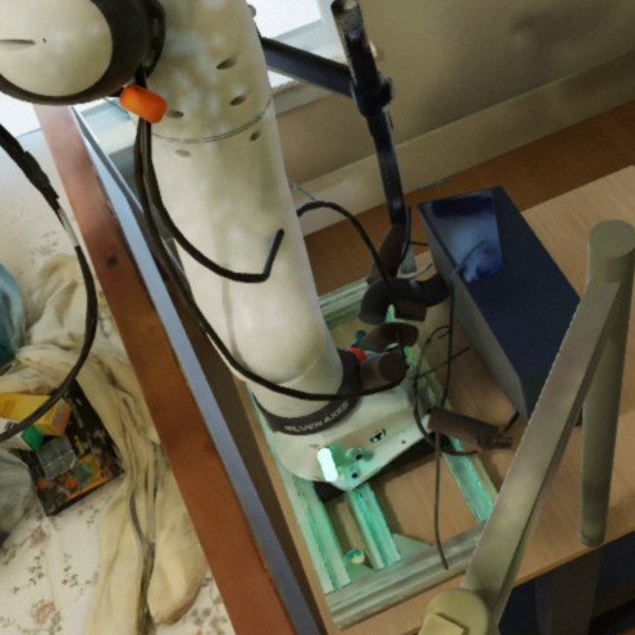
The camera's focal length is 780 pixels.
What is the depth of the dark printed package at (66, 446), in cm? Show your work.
Physical size: about 12.1 cm
Edges: (28, 466), (102, 428)
Size in pixels = sqrt((102 - 28)^2 + (466 - 428)^2) = 83 px
Depth = focal length * physical size / size in pixels = 780 * 12.1 / 83 = 113.7 cm
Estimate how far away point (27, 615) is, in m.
1.10
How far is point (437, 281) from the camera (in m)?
1.09
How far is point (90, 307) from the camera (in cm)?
70.0
